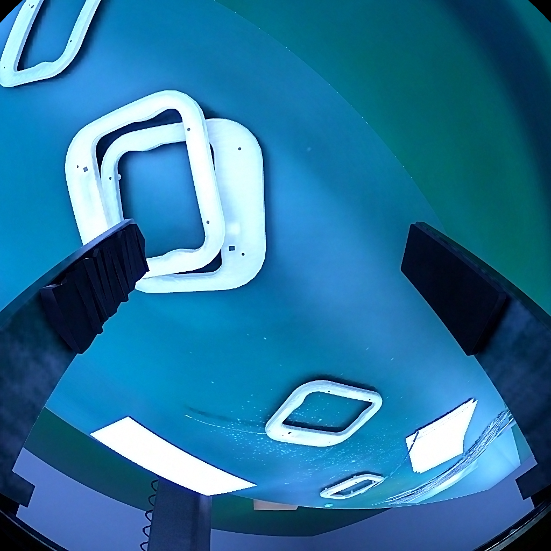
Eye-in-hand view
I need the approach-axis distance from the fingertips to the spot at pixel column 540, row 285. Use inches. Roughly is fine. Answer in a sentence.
The approach-axis offset between the TCP and the spot at pixel column 540, row 285 is 3 inches.
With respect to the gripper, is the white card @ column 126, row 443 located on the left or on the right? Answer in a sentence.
To grasp the white card @ column 126, row 443, the jaws have to slide left.
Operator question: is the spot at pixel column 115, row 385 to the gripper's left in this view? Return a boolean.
true
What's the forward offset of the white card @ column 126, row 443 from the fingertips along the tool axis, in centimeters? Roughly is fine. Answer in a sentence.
Depth-wise, along the approach, the white card @ column 126, row 443 lies in front of the fingers by 2 centimeters.
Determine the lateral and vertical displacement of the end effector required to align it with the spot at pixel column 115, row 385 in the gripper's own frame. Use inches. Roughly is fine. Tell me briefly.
Go 6 inches to the left and 6 inches down.
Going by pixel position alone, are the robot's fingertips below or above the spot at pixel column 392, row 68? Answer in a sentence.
In the photo, the robot's fingertips are below the spot at pixel column 392, row 68.
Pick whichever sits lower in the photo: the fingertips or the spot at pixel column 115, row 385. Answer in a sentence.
In the photo, the spot at pixel column 115, row 385 appears lower than the fingertips.
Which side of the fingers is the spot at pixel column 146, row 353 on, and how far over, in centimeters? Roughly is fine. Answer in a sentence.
With respect to the gripper tips, the lateral displacement of the spot at pixel column 146, row 353 is 10 centimeters to the left.
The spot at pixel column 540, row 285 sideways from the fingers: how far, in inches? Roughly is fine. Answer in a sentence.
The left-right offset of the spot at pixel column 540, row 285 with respect to the end effector is 12 inches to the right.
